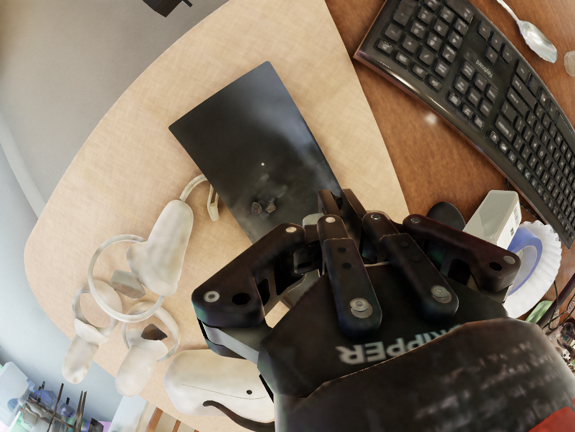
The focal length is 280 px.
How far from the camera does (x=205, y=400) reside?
0.29 m

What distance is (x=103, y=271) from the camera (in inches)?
12.79

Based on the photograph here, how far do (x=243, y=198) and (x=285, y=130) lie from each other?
0.07m

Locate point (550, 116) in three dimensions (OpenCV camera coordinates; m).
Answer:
(0.324, -0.123, 0.218)

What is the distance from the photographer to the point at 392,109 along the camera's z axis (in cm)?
24.7

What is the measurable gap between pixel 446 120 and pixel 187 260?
0.32m

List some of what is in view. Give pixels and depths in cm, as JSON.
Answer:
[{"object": "white vr controller", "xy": [139, 348], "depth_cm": 29.0}, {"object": "metal spoon", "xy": [544, 49], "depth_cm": 19.1}]

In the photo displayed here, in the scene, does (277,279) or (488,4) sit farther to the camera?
(488,4)

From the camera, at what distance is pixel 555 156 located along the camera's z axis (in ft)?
0.77

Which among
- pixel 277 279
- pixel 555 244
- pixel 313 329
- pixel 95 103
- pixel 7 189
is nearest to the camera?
pixel 313 329

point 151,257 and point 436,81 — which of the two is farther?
point 151,257

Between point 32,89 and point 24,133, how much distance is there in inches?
9.62

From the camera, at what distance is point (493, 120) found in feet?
0.74

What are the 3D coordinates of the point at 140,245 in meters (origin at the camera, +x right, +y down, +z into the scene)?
(-0.147, 0.029, 0.251)

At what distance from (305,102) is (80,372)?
0.43m

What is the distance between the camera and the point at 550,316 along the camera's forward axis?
319mm

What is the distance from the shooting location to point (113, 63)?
870 millimetres

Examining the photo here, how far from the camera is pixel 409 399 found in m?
0.03
